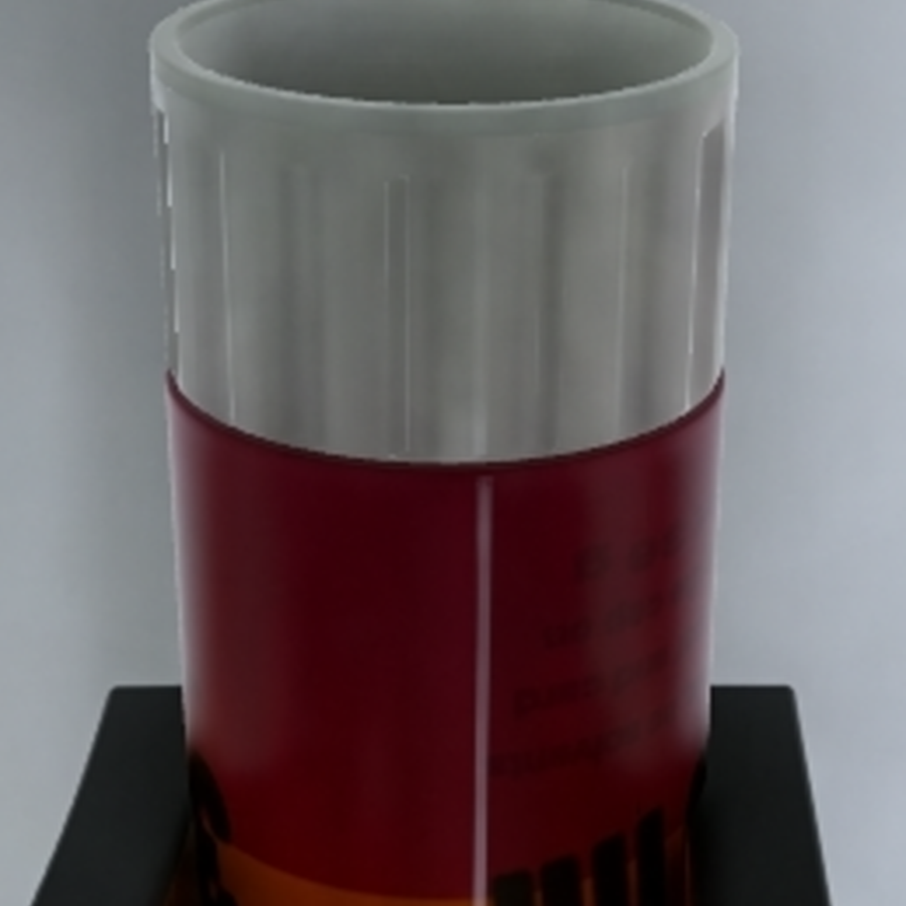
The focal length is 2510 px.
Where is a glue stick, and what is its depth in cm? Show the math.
Position in the image: (386, 778)
Opposite edges: (186, 748), (705, 748)
Size in the image = 705 - 186 = 519 px
True size ≈ 2.8 cm
Distance from the camera = focal length × true size / size in the image = 2510 × 2.8 / 519 = 13.5 cm
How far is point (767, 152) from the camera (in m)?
0.19
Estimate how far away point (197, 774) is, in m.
0.14
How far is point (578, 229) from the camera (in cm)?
11.5
